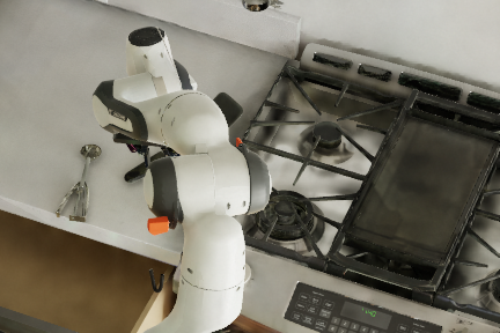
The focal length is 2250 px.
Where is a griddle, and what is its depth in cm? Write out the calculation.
Location: (401, 223)
Opposite edges: (372, 168), (471, 213)
Apparent span = sqrt((471 - 372)^2 + (213 - 168)^2) = 109 px
Physical span ≈ 22.0 cm
Depth = focal length * physical span / apparent span = 2250 * 22.0 / 109 = 454.1 cm
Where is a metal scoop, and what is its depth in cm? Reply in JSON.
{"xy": [90, 155], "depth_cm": 457.7}
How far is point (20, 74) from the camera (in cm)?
474.7
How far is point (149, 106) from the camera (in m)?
3.968
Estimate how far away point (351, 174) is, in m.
4.507
